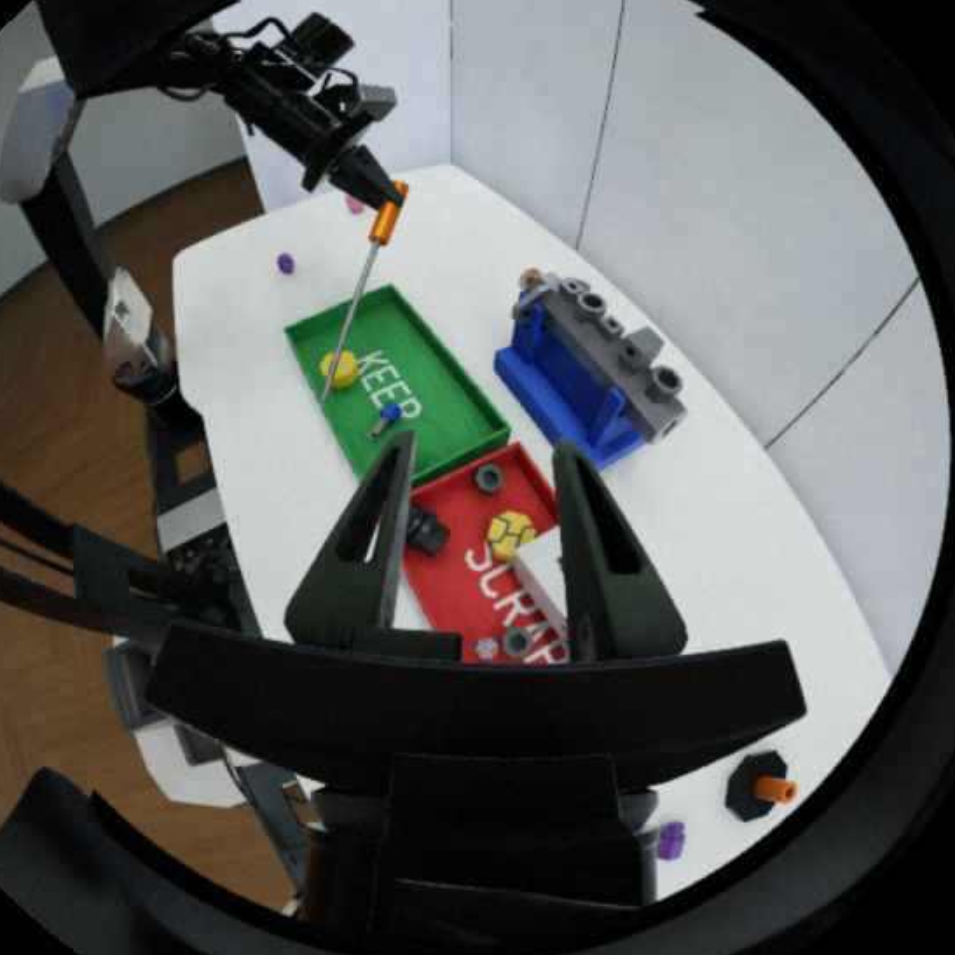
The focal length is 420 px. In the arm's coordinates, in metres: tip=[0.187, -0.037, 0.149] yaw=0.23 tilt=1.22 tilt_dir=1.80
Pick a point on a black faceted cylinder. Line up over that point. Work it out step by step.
Black faceted cylinder: at (432, 529)
Spot straight below the gripper: (459, 592)
Gap right in the picture ≈ -0.025 m
Gap up in the picture ≈ 0.044 m
Picture right, in the arm's axes = (cos(yaw), sin(yaw)) = (cos(0.23), sin(0.23)) = (0.974, 0.228)
Picture up, in the arm's axes = (-sin(yaw), cos(yaw)) = (-0.228, 0.974)
Move = gap right × picture right + gap up × picture up = -0.025 × (0.974, 0.228) + 0.044 × (-0.228, 0.974) = (-0.034, 0.037) m
Goal = tip + move = (0.187, -0.037) + (-0.034, 0.037) = (0.153, 0.000) m
Length of the move = √((-0.034)² + 0.037²) = 0.050 m
Lined up before moving (within 0.02 m)? 0.050 ≥ 0.02, so no
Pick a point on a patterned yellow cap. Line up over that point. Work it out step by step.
Patterned yellow cap: at (505, 542)
Spot straight below the gripper: (459, 592)
Gap right in the picture ≈ 0.035 m
Gap up in the picture ≈ 0.038 m
Picture right, in the arm's axes = (cos(yaw), sin(yaw)) = (cos(0.23), sin(0.23)) = (0.974, 0.228)
Picture up, in the arm's axes = (-sin(yaw), cos(yaw)) = (-0.228, 0.974)
Move = gap right × picture right + gap up × picture up = 0.035 × (0.974, 0.228) + 0.038 × (-0.228, 0.974) = (0.025, 0.045) m
Goal = tip + move = (0.187, -0.037) + (0.025, 0.045) = (0.212, 0.008) m
Length of the move = √(0.025² + 0.045²) = 0.051 m
Lined up before moving (within 0.02 m)? 0.051 ≥ 0.02, so no
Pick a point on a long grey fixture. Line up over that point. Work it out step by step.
Long grey fixture: at (577, 313)
Spot straight below the gripper: (459, 592)
Gap right in the picture ≈ 0.089 m
Gap up in the picture ≈ 0.210 m
Picture right, in the arm's axes = (cos(yaw), sin(yaw)) = (cos(0.23), sin(0.23)) = (0.974, 0.228)
Picture up, in the arm's axes = (-sin(yaw), cos(yaw)) = (-0.228, 0.974)
Move = gap right × picture right + gap up × picture up = 0.089 × (0.974, 0.228) + 0.210 × (-0.228, 0.974) = (0.039, 0.225) m
Goal = tip + move = (0.187, -0.037) + (0.039, 0.225) = (0.226, 0.188) m
Length of the move = √(0.039² + 0.225²) = 0.228 m
Lined up before moving (within 0.02 m)? 0.228 ≥ 0.02, so no
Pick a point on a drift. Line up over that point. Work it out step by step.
Drift: at (386, 215)
Spot straight below the gripper: (459, 592)
Gap right in the picture ≈ -0.084 m
Gap up in the picture ≈ 0.297 m
Picture right, in the arm's axes = (cos(yaw), sin(yaw)) = (cos(0.23), sin(0.23)) = (0.974, 0.228)
Picture up, in the arm's axes = (-sin(yaw), cos(yaw)) = (-0.228, 0.974)
Move = gap right × picture right + gap up × picture up = -0.084 × (0.974, 0.228) + 0.297 × (-0.228, 0.974) = (-0.150, 0.270) m
Goal = tip + move = (0.187, -0.037) + (-0.150, 0.270) = (0.037, 0.233) m
Length of the move = √((-0.150)² + 0.270²) = 0.309 m
Lined up before moving (within 0.02 m)? 0.309 ≥ 0.02, so no
